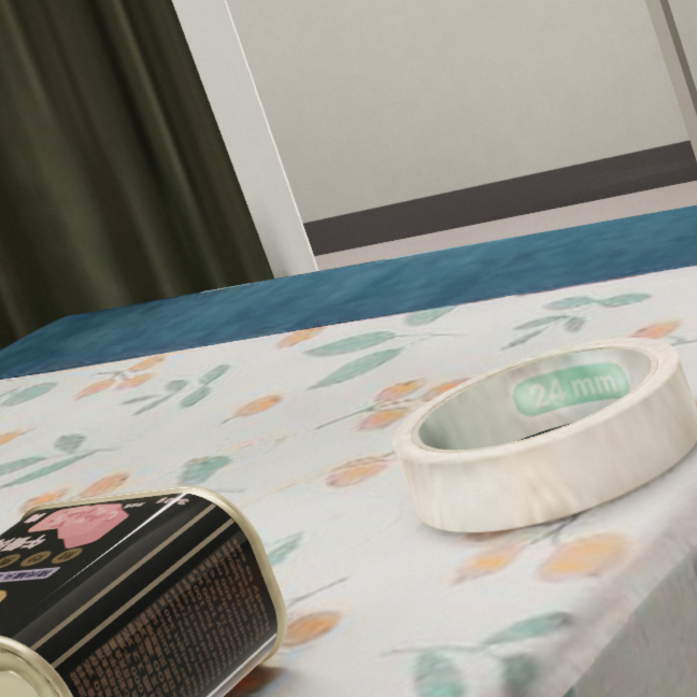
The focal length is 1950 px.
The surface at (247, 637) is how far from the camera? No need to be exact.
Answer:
21 inches
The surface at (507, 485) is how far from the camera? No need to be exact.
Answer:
23 inches
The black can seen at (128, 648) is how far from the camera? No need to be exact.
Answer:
19 inches
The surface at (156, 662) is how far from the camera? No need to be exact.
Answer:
20 inches
